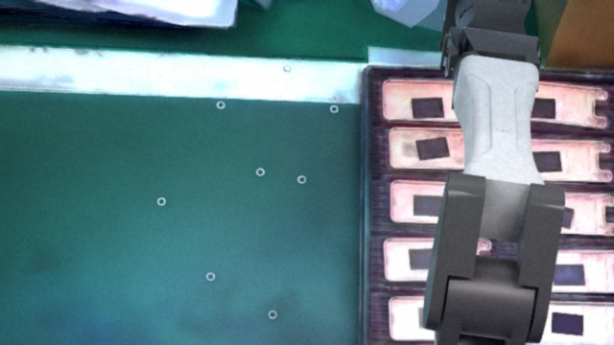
estimated depth of the pink case at (x=430, y=93) ... 1.92 meters
larger camera distance the point at (x=480, y=301) or the point at (x=283, y=310) ... the point at (x=283, y=310)
lens-to-point at (x=96, y=114) distance ... 1.90 meters
camera depth of the point at (x=408, y=333) ... 1.83 meters
